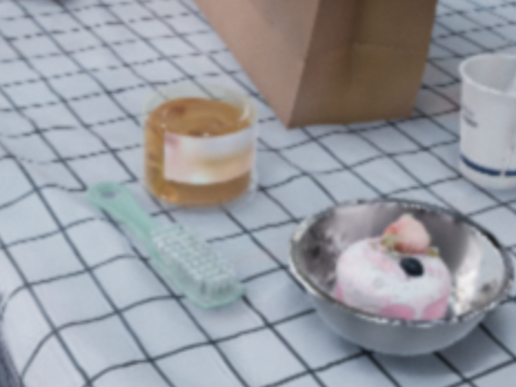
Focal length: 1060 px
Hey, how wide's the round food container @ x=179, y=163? About 79 millimetres, judging by the image.
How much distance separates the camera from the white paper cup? 794 millimetres or so.
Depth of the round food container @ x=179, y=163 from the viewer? 718 millimetres, roughly.
